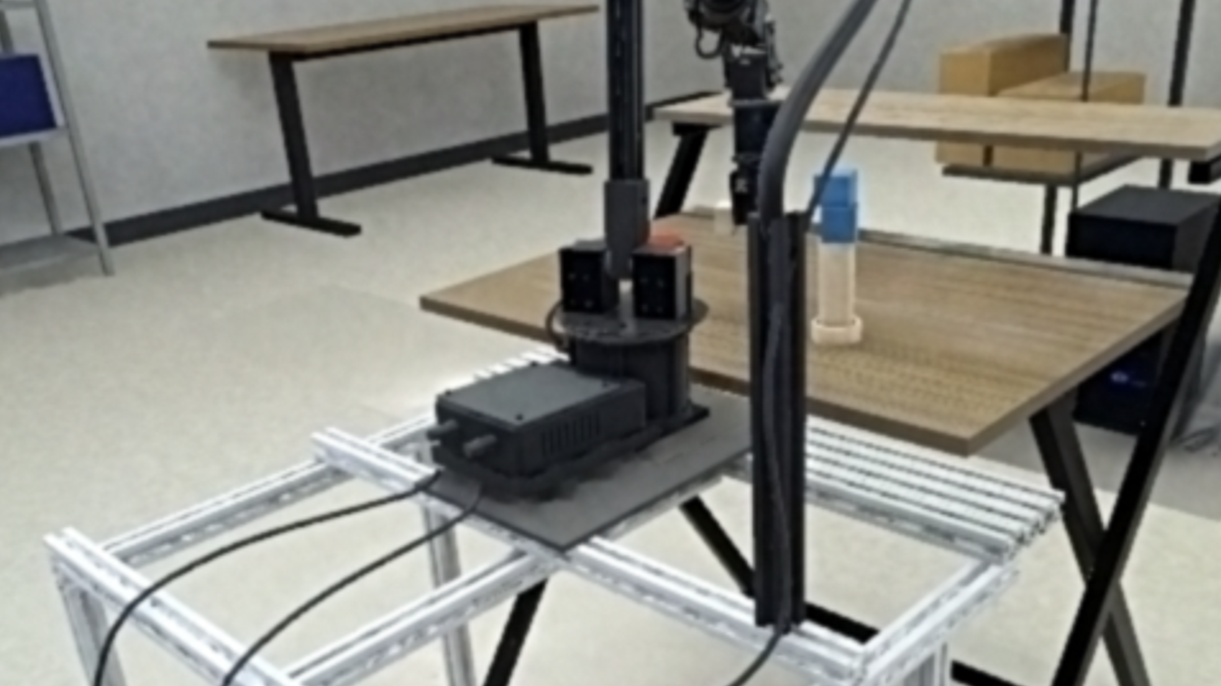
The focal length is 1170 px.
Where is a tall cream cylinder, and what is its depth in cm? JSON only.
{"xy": [833, 287], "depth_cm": 100.7}
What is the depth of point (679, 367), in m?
0.854
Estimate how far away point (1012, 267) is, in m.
1.201
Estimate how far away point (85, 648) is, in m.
0.811
